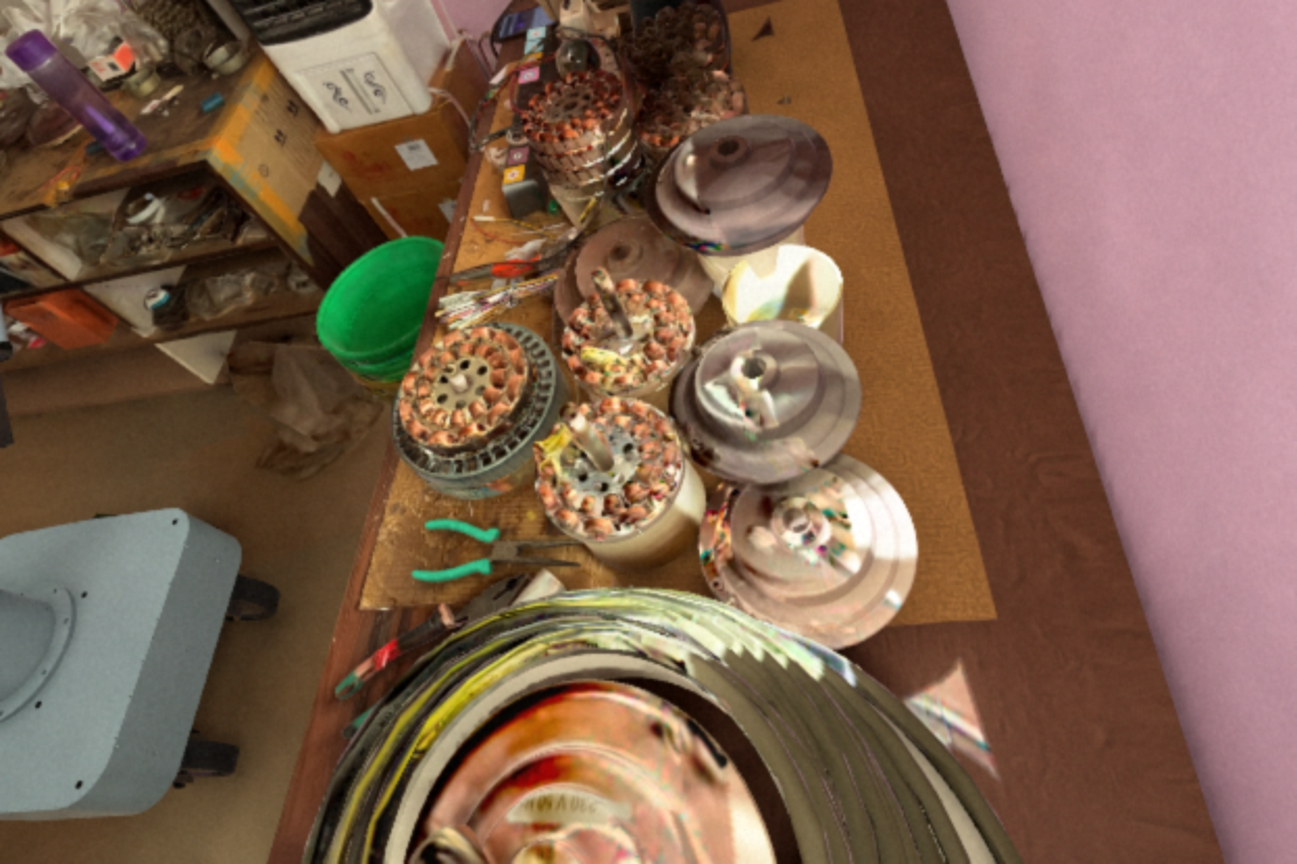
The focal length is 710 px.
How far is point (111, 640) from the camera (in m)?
1.247
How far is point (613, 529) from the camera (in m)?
0.534
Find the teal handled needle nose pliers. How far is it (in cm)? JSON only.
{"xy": [498, 550], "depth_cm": 65.2}
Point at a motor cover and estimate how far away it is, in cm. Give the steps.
Position in the image: (702, 182)
Opposite edges: (647, 216), (830, 155)
Apparent size = sqrt((830 - 647)^2 + (216 - 155)^2) = 193 px
Physical size: about 16.7 cm
Distance = focal length * physical size / apparent size = 710 * 16.7 / 193 = 61.4 cm
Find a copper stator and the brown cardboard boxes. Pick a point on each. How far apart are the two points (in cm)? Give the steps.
Copper stator: pixel (631, 448), depth: about 56.3 cm
Brown cardboard boxes: pixel (409, 165), depth: about 163.7 cm
Offset in the image plane: about 69.7 cm
Depth offset = 163.7 - 56.3 = 107.4 cm
Straight-line distance = sqrt(offset in the image plane^2 + depth offset^2) = sqrt(69.7^2 + 107.4^2) = 128.0 cm
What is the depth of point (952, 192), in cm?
72.9
